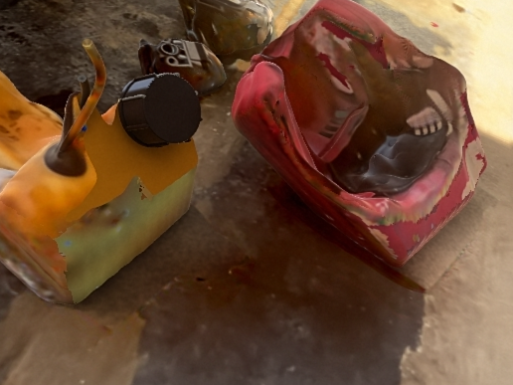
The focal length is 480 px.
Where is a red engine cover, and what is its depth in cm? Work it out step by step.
Position in the image: (364, 99)
Opposite edges: (283, 32), (456, 214)
Size in pixels = √((456 − 283)² + (214 − 32)²) = 251 px
Real size ≈ 23.3 cm
Depth = focal length × real size ÷ size in pixels = 480 × 23.3 ÷ 251 = 44.6 cm
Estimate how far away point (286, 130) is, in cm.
34.5
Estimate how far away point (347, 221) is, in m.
0.396
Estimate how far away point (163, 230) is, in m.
0.378
